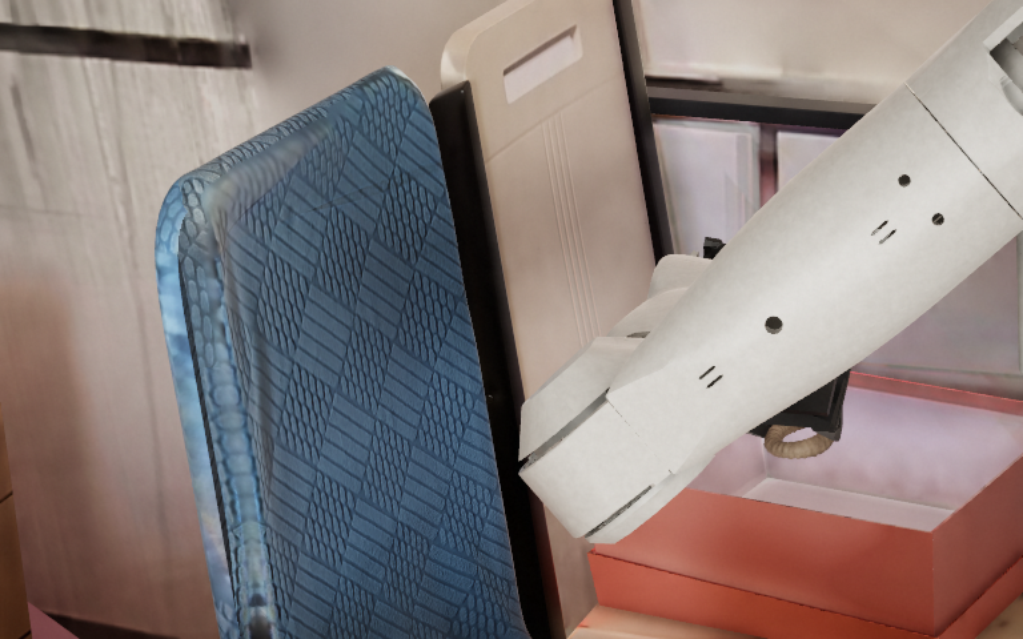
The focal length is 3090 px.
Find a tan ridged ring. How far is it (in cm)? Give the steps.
Location: (813, 447)
Opposite edges: (764, 439), (829, 447)
Size in pixels = sqrt((829 - 764)**2 + (447 - 439)**2) = 65 px
Actual size ~ 5.3 cm
Depth = focal length * actual size / size in pixels = 3090 * 5.3 / 65 = 252.0 cm
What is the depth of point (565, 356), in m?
2.60
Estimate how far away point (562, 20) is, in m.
2.61
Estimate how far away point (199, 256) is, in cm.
213.4
